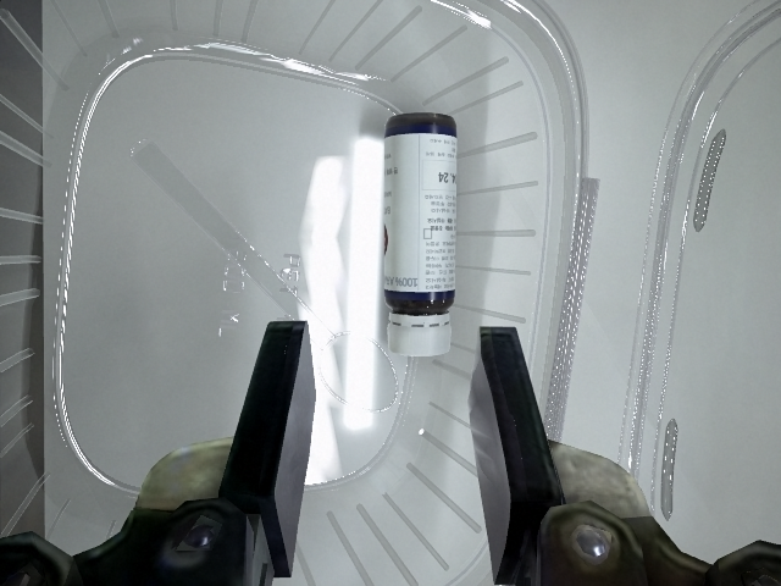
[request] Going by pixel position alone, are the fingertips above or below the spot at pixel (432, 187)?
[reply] The fingertips appear below the spot at pixel (432, 187) in the photo.
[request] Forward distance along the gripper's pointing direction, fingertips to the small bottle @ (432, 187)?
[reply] 8.5 centimetres more.
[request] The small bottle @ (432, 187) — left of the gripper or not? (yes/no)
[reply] No
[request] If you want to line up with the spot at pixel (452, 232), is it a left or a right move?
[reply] My answer: right.
